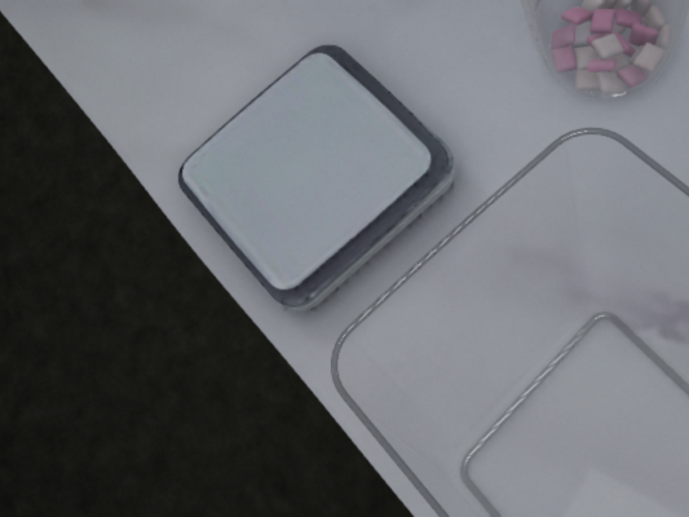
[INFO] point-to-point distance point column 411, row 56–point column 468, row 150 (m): 0.07
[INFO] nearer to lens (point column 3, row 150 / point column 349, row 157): point column 349, row 157
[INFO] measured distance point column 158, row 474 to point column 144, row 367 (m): 0.16
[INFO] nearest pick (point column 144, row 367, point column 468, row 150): point column 468, row 150
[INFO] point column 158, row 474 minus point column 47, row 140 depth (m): -0.27
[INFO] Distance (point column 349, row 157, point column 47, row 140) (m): 1.16
